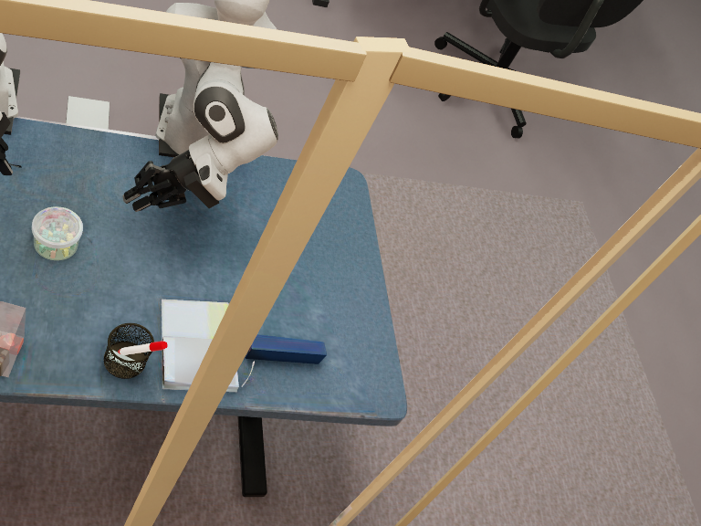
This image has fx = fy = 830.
whether pixel column 434, row 523 is farther from the viewer than the dark blue box at column 298, row 352
(a) No
(b) Yes
Answer: b
whether pixel column 399, row 282 is farther from the viewer than the black mesh pen holder at column 128, row 372
(a) No
(b) Yes
Answer: b
whether pixel column 234, row 134 is farther from the viewer than pixel column 373, row 467
(a) Yes
(b) No
Answer: b
